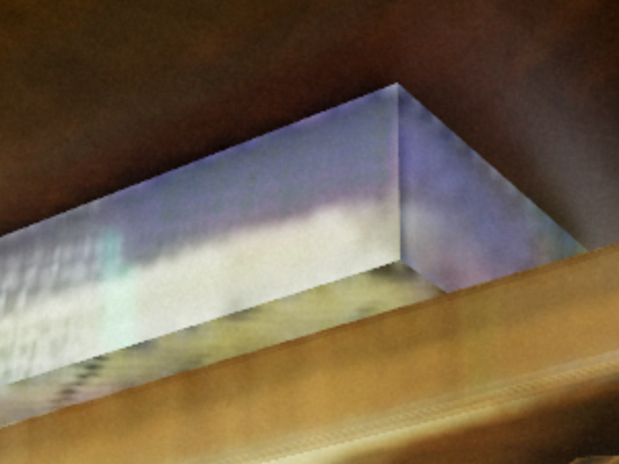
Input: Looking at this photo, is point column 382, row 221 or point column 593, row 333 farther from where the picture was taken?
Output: point column 382, row 221
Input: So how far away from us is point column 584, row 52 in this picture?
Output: 29.4 cm
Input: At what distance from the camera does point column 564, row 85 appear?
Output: 30.4 cm
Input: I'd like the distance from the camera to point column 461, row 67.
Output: 29.9 cm
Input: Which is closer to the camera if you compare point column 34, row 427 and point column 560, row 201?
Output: point column 34, row 427
